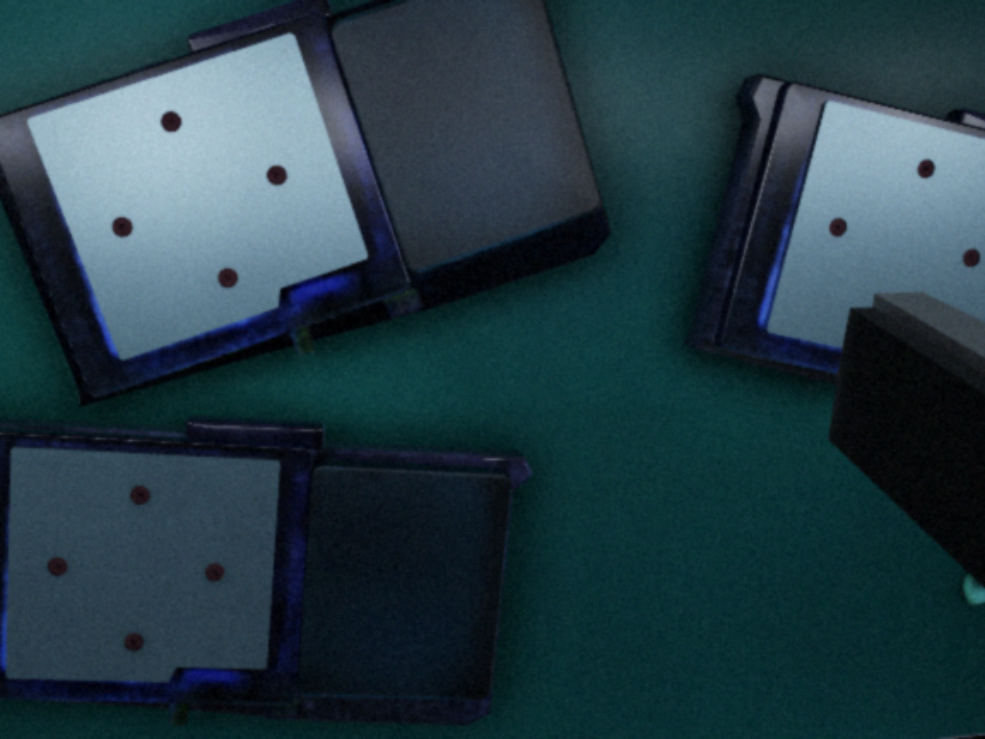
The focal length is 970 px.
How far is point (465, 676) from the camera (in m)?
0.218
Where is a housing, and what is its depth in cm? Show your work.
Position in the image: (300, 151)
Endpoints: (29, 270), (569, 82)
Size in the image = √((569 - 29)² + (270 - 82)²) = 572 px
Real size ≈ 11.6 cm
Distance = focal length × real size / size in the image = 970 × 11.6 / 572 = 19.7 cm
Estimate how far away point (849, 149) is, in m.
0.208
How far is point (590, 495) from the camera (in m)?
0.229
